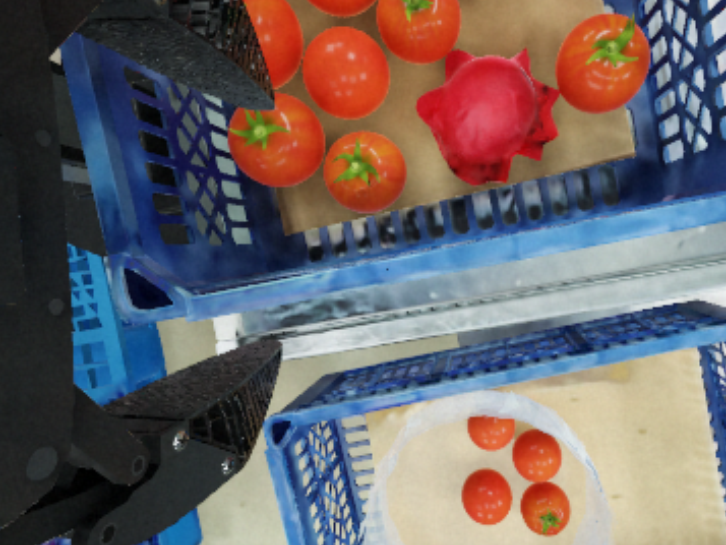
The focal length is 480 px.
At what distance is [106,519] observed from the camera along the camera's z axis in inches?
4.19

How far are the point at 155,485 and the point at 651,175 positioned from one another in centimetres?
35.7

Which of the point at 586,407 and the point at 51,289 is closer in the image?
the point at 51,289

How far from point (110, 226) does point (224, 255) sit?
0.299 ft

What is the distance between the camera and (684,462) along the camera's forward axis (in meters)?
0.52

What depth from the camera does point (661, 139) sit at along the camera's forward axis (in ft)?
1.02

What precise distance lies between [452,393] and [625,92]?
29.2 centimetres

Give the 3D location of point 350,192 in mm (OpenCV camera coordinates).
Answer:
(-3, -53, 325)

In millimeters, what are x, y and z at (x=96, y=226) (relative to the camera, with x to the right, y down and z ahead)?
(-500, -90, 1068)

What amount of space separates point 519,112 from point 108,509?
28.8 cm

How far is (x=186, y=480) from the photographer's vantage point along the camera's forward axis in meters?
0.13

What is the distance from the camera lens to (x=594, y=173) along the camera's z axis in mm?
336

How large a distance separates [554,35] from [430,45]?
0.10 m

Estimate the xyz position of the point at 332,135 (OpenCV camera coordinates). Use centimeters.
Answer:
(-1.7, -10.4, 37.5)

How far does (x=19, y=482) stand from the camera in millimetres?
74

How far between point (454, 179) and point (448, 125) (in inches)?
1.72

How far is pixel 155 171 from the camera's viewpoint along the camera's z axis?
36.31 inches

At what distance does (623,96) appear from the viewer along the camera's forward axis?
0.925 ft

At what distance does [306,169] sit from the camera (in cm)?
34.4
